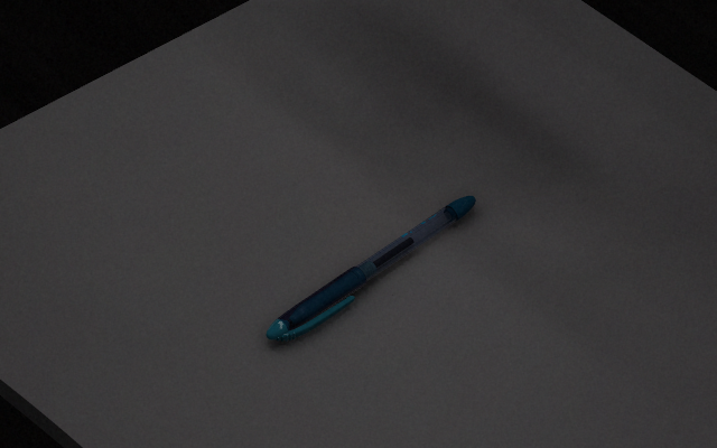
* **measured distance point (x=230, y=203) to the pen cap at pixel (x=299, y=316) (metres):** 0.12
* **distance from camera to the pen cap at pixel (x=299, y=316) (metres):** 1.49
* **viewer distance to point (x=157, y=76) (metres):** 1.67
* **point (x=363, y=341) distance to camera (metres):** 1.48
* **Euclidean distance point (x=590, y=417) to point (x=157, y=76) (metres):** 0.39
